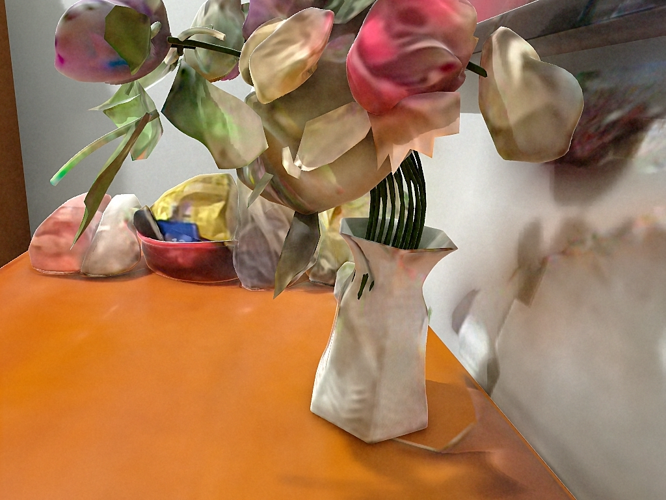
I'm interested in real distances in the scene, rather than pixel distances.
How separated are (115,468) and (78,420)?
0.064 meters

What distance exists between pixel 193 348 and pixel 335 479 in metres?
0.212

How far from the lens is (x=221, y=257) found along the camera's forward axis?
0.588 m

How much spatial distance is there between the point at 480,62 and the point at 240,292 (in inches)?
18.26

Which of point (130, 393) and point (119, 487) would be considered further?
point (130, 393)

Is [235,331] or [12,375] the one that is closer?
[12,375]

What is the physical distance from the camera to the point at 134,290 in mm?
544

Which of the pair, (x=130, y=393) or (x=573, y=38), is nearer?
(x=573, y=38)

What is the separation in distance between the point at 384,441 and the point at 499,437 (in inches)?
4.15

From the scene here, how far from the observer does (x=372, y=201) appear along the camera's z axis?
0.322 metres

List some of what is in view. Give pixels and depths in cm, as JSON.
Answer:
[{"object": "red round container", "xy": [203, 263], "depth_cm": 58.0}, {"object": "artificial flower bouquet", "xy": [370, 91], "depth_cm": 17.6}, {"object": "white bag", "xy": [105, 251], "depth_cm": 57.0}]

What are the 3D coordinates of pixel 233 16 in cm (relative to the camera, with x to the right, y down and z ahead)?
(-5.9, -13.7, 23.9)

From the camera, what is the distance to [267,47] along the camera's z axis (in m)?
0.183

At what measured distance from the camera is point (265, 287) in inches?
23.35

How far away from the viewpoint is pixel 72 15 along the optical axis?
18.5cm

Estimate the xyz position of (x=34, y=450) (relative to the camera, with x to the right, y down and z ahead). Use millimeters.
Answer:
(-212, 142, 289)

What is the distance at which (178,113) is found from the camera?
218 millimetres

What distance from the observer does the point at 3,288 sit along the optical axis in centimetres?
50.7
